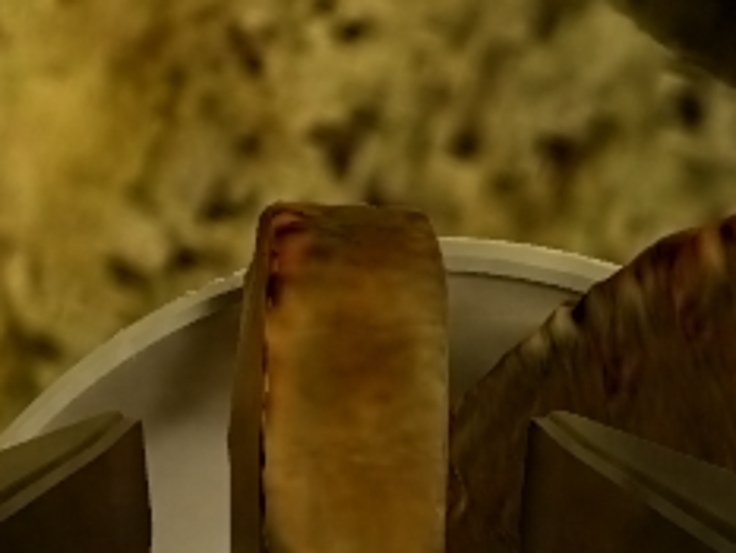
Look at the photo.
**Question:** the depth at the spot at pixel (611,102)? I need it in centimeters. Round it.
**Answer:** 21 cm

**Question:** Estimate depth: the spot at pixel (187,358). I need it in centimeters. Round it.
**Answer:** 17 cm

**Question:** Next, the distance between the spot at pixel (399,402) and the spot at pixel (611,102). I need it in centimeters. Round it.
**Answer:** 10 cm

**Question:** Distance of the spot at pixel (266,156) from the lens? I need it in centimeters. Round it.
**Answer:** 23 cm

**Question:** Quick one: how much further out is the spot at pixel (399,402) than the spot at pixel (570,513)? I need it in centimeters. Round it.
**Answer:** 2 cm

**Question:** Which is farther from the spot the photo was taken from, the spot at pixel (519,124) or the spot at pixel (30,418)?
**Answer:** the spot at pixel (519,124)

**Question:** Length of the straight line joining the spot at pixel (30,418) and the spot at pixel (570,513)? I need it in centimeters. Round it.
**Answer:** 8 cm

